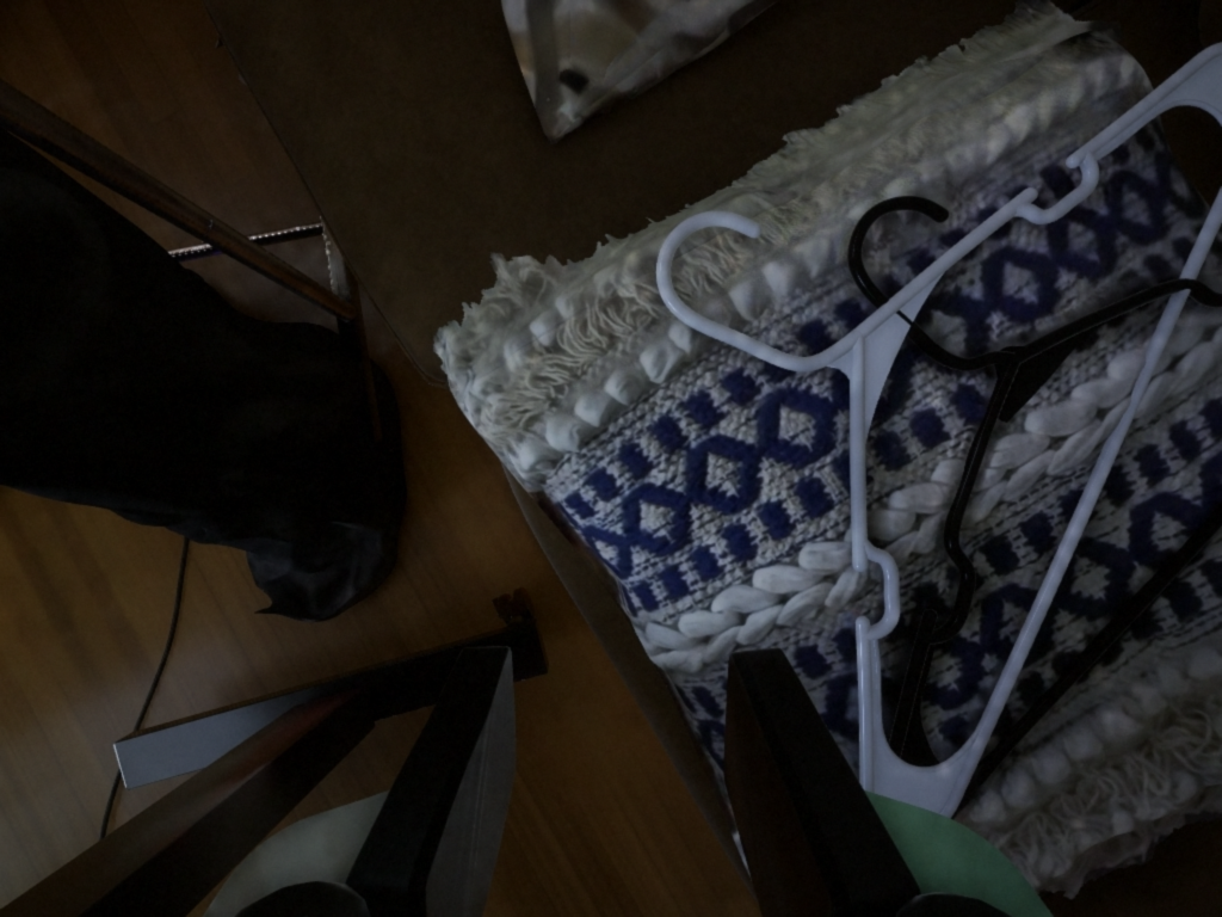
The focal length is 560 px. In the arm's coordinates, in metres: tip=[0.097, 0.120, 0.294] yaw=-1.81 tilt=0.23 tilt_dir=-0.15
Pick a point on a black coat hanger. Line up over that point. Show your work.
Black coat hanger: pixel (1044, 357)
Going straight down, the gripper lands at: (622, 535)
Error right in the image ≈ 0.201 m
Error up in the image ≈ 0.088 m
Image right, in the arm's axes = (cos(yaw), sin(yaw)) = (cos(-1.81), sin(-1.81)) = (-0.237, -0.972)
Image up, in the arm's axes = (-sin(yaw), cos(yaw)) = (0.972, -0.237)
Move = error right · image right + error up · image up = 0.201 · (-0.237, -0.972) + 0.088 · (0.972, -0.237) = (0.038, -0.216) m
Goal = tip + move = (0.097, 0.120) + (0.038, -0.216) = (0.135, -0.096) m
Length of the move = √(0.038² + (-0.216)²) = 0.219 m
Already lined up (within 0.02 m)? 0.219 ≥ 0.02, so no
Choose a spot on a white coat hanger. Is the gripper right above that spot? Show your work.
White coat hanger: pixel (886, 771)
Going straight down, the gripper lands at: (622, 535)
Error right in the image ≈ 0.124 m
Error up in the image ≈ -0.107 m
Image right, in the arm's axes = (cos(yaw), sin(yaw)) = (cos(-1.81), sin(-1.81)) = (-0.237, -0.972)
Image up, in the arm's axes = (-sin(yaw), cos(yaw)) = (0.972, -0.237)
Move = error right · image right + error up · image up = 0.124 · (-0.237, -0.972) + (-0.107) · (0.972, -0.237) = (-0.133, -0.095) m
Goal = tip + move = (0.097, 0.120) + (-0.133, -0.095) = (-0.036, 0.025) m
Length of the move = √((-0.133)² + (-0.095)²) = 0.163 m
Lined up (within 0.02 m)? 0.163 ≥ 0.02, so no
